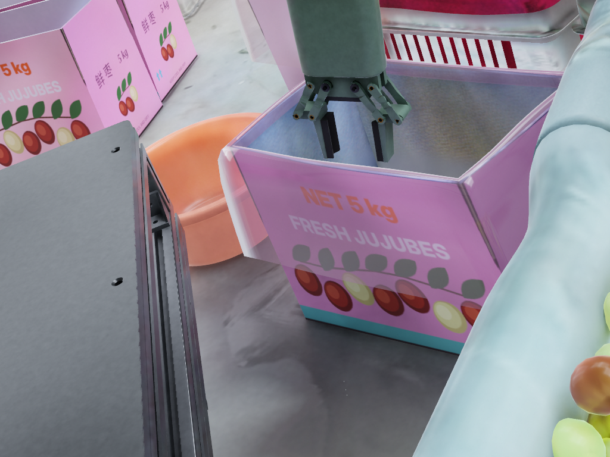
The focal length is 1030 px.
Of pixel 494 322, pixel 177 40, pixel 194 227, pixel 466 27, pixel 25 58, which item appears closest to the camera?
pixel 494 322

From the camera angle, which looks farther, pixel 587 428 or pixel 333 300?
pixel 333 300

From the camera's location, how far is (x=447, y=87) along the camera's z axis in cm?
115.3

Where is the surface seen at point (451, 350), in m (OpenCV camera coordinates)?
(0.160, 0.134, 1.132)

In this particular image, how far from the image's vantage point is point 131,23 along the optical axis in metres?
1.922

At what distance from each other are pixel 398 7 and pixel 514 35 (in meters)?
0.171

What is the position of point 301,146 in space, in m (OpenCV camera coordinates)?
(-0.005, -0.098, 1.235)

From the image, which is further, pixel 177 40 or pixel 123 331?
pixel 177 40

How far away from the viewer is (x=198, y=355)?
87.3cm

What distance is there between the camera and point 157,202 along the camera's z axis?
1.015 m

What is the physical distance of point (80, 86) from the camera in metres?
1.772

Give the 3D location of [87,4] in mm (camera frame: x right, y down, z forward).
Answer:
(-378, -390, 1796)

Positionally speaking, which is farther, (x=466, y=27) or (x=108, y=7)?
(x=108, y=7)

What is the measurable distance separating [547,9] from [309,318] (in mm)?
461

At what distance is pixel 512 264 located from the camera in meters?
0.640

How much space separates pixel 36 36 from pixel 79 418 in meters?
1.229

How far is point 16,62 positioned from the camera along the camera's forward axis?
1.783 metres

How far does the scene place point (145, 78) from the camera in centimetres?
194.2

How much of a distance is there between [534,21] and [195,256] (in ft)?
1.834

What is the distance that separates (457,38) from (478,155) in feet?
0.606

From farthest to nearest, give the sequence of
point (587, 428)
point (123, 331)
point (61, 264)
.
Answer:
point (61, 264), point (123, 331), point (587, 428)

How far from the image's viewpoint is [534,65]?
4.039 feet

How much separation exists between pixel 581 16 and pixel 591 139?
480 millimetres
